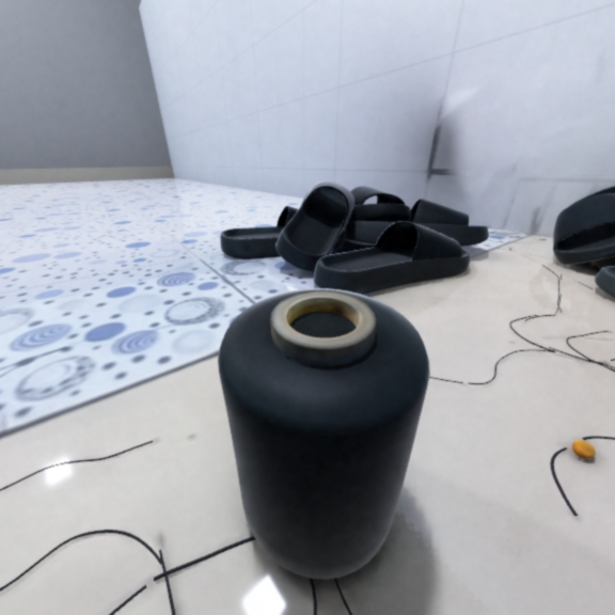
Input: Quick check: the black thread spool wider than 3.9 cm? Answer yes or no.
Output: Yes
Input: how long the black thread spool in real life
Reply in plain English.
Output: The true length of the black thread spool, not its pixel size, is 10.7 cm.
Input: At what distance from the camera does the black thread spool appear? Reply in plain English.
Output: The distance from the camera to the black thread spool is 7.4 cm.
